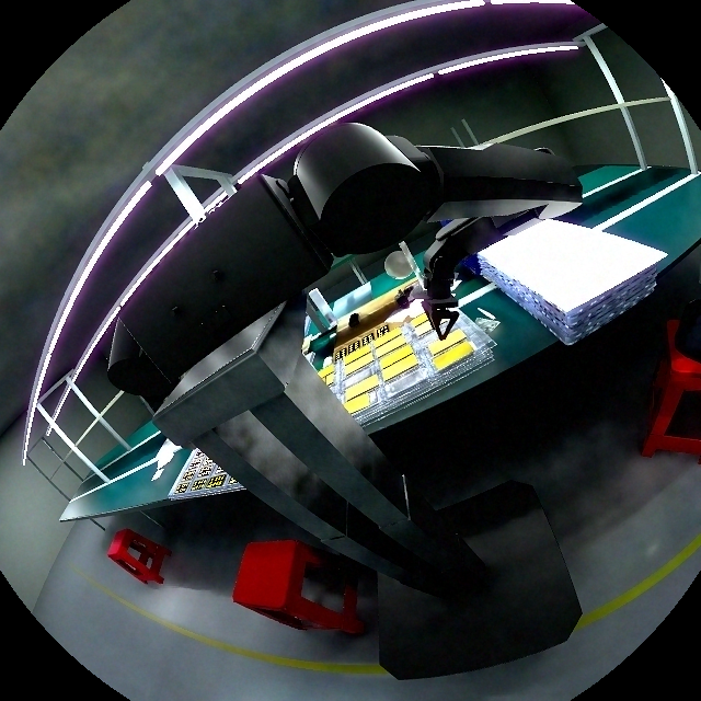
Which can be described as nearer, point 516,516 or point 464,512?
point 516,516

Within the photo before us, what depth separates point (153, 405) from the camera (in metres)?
0.421

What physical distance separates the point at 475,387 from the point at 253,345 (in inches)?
22.61

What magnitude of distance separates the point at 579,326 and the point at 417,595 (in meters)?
0.900

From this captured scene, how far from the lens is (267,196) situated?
0.736ft

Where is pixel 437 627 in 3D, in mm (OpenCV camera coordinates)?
(257, 815, 528)

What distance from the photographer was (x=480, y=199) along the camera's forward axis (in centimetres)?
27.7

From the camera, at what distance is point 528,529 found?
63.7cm

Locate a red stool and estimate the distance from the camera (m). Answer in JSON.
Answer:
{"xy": [277, 561], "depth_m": 0.800}

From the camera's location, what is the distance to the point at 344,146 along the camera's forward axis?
218 mm

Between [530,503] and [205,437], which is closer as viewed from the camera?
[205,437]

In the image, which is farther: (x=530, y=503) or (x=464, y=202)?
(x=530, y=503)

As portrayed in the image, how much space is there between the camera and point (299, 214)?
0.852 ft

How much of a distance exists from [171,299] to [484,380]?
2.093 feet

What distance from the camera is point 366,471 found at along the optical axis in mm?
278

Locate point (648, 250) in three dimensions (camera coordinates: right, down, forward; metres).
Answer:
(0.757, -0.254, 0.402)

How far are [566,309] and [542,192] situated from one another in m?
0.296

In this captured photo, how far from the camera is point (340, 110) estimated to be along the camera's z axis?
3.478 feet

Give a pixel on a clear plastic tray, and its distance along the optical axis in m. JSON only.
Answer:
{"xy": [382, 391], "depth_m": 0.720}
